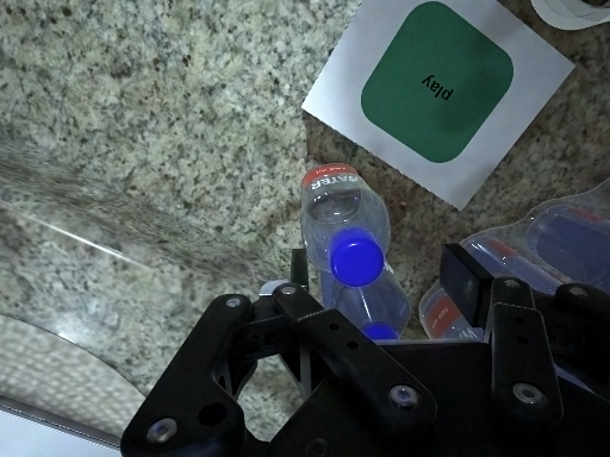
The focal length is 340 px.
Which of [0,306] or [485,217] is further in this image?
[485,217]

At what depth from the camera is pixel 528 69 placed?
26.2cm

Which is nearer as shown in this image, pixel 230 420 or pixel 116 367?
pixel 230 420

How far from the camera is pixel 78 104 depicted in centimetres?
32.7

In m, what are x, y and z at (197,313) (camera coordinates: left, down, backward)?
(0.084, 0.066, -0.269)

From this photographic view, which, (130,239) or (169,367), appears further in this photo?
(130,239)

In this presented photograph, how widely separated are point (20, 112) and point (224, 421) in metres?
0.393

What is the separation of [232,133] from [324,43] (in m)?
0.119

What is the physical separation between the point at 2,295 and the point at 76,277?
6.0 cm

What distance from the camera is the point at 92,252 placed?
251 millimetres

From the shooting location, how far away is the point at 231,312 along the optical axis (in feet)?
0.356

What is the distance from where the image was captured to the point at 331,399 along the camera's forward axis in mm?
79

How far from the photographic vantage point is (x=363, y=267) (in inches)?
7.52

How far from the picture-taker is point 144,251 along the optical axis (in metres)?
0.264

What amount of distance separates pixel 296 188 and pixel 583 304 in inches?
10.87

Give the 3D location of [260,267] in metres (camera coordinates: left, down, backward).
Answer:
(0.047, 0.041, -0.363)

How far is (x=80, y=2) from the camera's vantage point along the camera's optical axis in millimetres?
300
